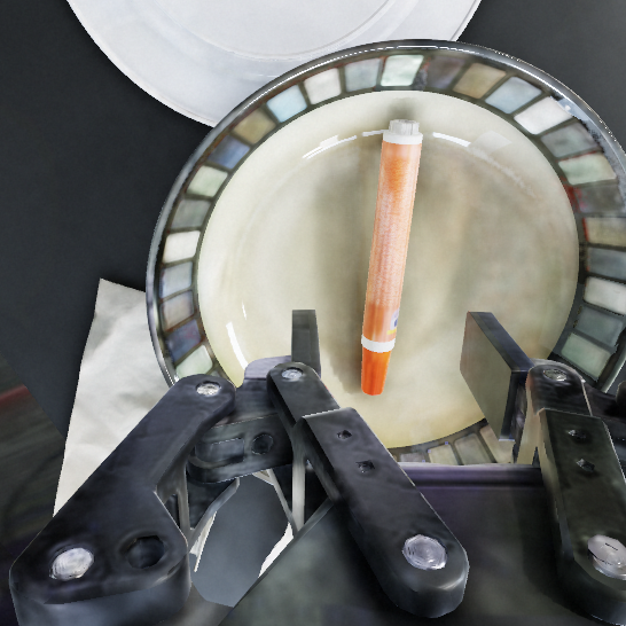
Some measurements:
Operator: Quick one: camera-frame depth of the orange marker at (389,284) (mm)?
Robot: The depth is 247 millimetres.
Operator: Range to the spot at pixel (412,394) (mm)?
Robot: The spot at pixel (412,394) sits about 288 millimetres away.
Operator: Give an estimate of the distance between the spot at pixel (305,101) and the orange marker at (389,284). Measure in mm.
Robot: I get 88 millimetres.
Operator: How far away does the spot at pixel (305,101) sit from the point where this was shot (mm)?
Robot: The camera is 204 millimetres from the spot at pixel (305,101).
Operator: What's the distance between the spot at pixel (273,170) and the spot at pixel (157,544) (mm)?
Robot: Straight line: 181 millimetres.
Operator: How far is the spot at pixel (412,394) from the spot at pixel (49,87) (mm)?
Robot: About 225 millimetres apart.
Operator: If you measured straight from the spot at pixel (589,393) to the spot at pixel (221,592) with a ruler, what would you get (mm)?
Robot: Close to 313 millimetres.
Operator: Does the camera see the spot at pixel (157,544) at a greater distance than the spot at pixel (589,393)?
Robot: no
